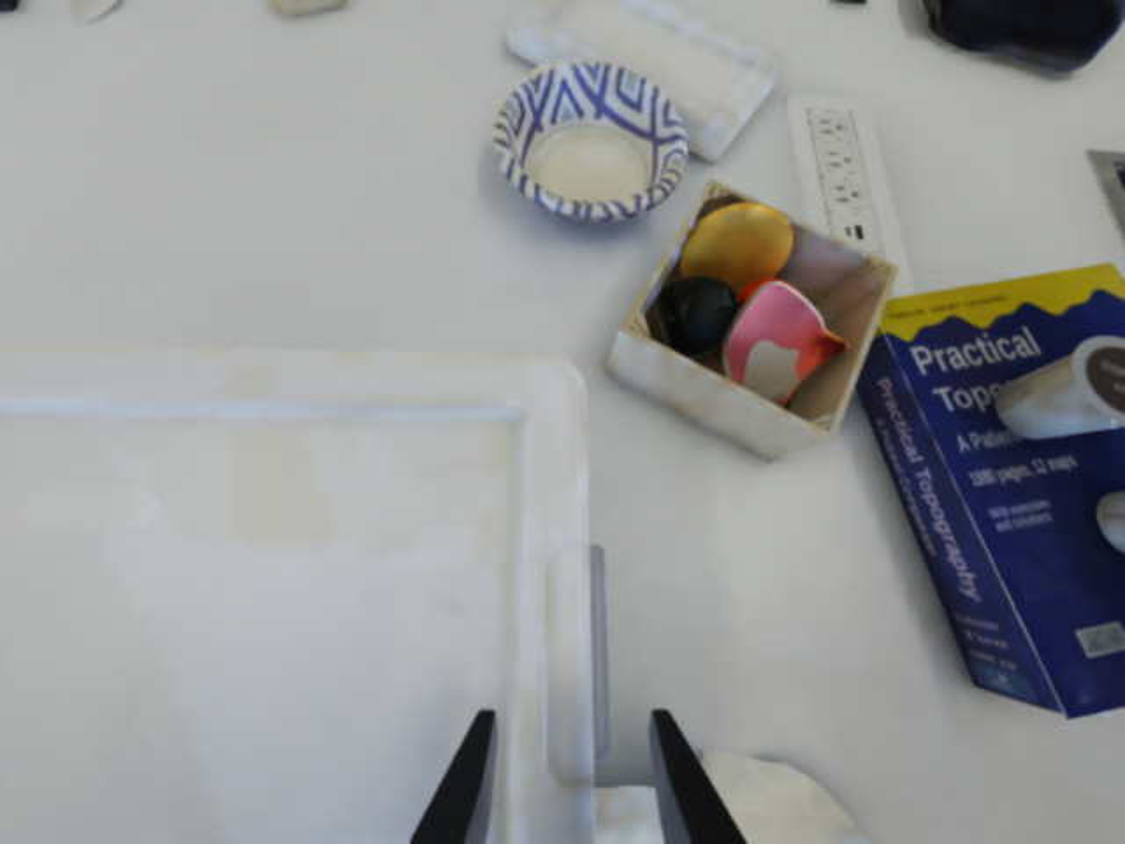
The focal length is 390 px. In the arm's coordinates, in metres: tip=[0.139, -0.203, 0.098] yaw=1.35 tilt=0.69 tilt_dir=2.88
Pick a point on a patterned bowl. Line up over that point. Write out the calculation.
Patterned bowl: at (619, 127)
Going straight down, the gripper lands at: (568, 688)
Gap right in the picture ≈ 0.051 m
Gap up in the picture ≈ 0.380 m
Picture right, in the arm's axes = (cos(yaw), sin(yaw)) = (cos(1.35), sin(1.35)) = (0.219, 0.976)
Picture up, in the arm's axes = (-sin(yaw), cos(yaw)) = (-0.976, 0.219)
Move = gap right × picture right + gap up × picture up = 0.051 × (0.219, 0.976) + 0.380 × (-0.976, 0.219) = (-0.360, 0.133) m
Target = tip + move = (0.139, -0.203) + (-0.360, 0.133) = (-0.221, -0.070) m
Distance to move = √((-0.360)² + 0.133²) = 0.384 m
Lined up already (within 0.02 m)? 0.384 ≥ 0.02, so no
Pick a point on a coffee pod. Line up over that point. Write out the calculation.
Coffee pod: at (1083, 377)
Going straight down, the gripper lands at: (568, 688)
Gap right in the picture ≈ 0.262 m
Gap up in the picture ≈ 0.121 m
Picture right, in the arm's axes = (cos(yaw), sin(yaw)) = (cos(1.35), sin(1.35)) = (0.219, 0.976)
Picture up, in the arm's axes = (-sin(yaw), cos(yaw)) = (-0.976, 0.219)
Move = gap right × picture right + gap up × picture up = 0.262 × (0.219, 0.976) + 0.121 × (-0.976, 0.219) = (-0.061, 0.282) m
Target = tip + move = (0.139, -0.203) + (-0.061, 0.282) = (0.078, 0.079) m
Distance to move = √((-0.061)² + 0.282²) = 0.289 m
Lined up already (within 0.02 m)? 0.289 ≥ 0.02, so no
